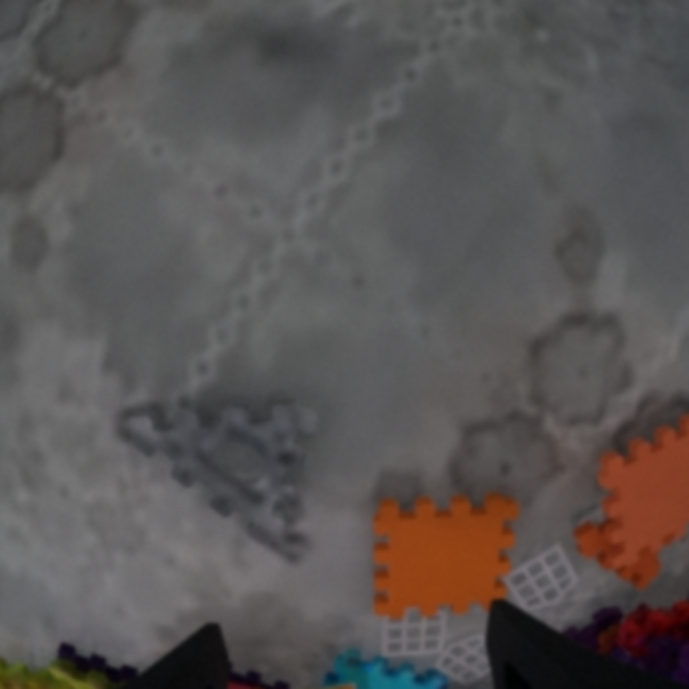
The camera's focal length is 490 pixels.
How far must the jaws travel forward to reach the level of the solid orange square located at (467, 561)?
4.7 cm
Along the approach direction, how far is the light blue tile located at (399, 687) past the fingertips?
5.1 cm
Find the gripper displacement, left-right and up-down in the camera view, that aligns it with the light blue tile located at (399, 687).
right by 1.8 cm and down by 8.1 cm
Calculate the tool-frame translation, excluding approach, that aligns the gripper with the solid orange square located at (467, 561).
right by 3.8 cm and down by 1.4 cm
